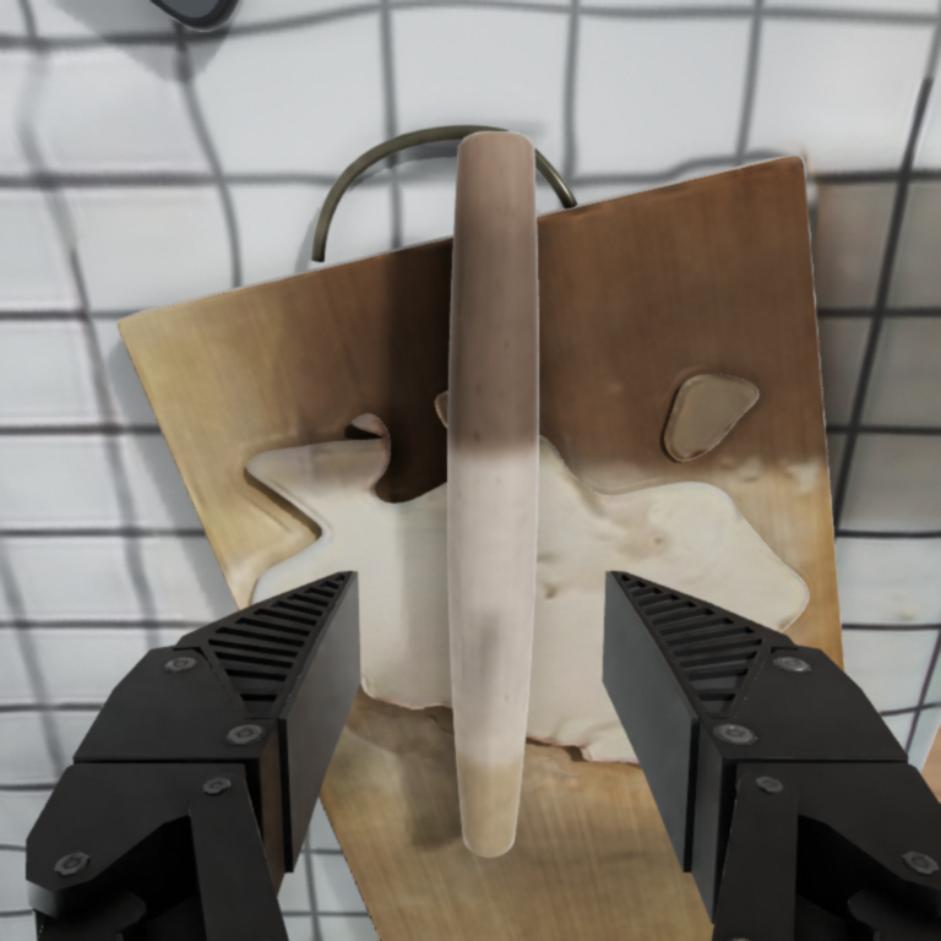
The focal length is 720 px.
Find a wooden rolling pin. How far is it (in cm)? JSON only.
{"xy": [491, 413], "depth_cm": 18.2}
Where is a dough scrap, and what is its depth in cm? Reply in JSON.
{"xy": [700, 404], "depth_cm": 21.0}
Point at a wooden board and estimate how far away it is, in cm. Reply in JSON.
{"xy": [746, 289], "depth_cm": 20.1}
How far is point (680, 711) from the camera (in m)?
0.11
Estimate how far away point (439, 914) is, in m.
0.29
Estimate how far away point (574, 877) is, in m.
0.29
